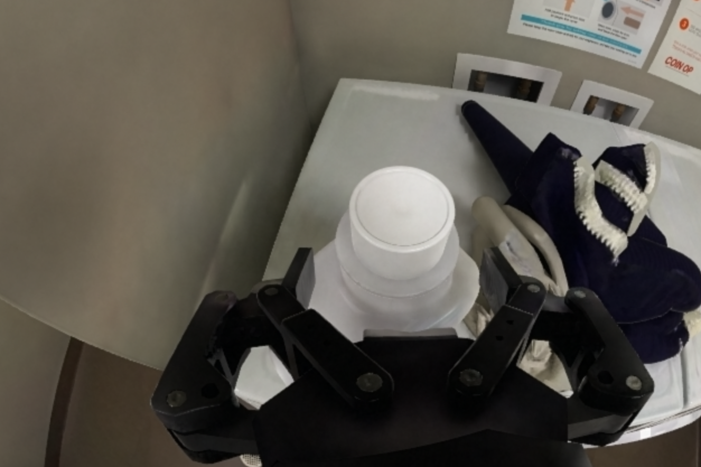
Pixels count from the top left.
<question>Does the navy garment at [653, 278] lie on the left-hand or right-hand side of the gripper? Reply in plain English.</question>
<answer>The answer is right.</answer>
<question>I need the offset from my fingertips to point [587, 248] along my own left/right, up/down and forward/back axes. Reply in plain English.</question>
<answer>Estimate: 23.7 cm to the right, 7.4 cm down and 14.1 cm forward.</answer>
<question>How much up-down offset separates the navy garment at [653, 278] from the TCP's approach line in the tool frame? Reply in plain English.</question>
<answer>Jog 9.5 cm down.</answer>
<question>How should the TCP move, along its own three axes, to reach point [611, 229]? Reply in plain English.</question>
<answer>In the gripper's frame, the offset from the fingertips to point [611, 229] is 25.5 cm to the right, 4.4 cm down and 12.6 cm forward.</answer>
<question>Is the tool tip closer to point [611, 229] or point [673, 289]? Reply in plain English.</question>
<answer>Point [611, 229].</answer>
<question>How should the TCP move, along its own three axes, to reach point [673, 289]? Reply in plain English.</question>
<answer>Measured from the fingertips in the gripper frame, point [673, 289] lies 35.1 cm to the right, 10.5 cm down and 7.2 cm forward.</answer>
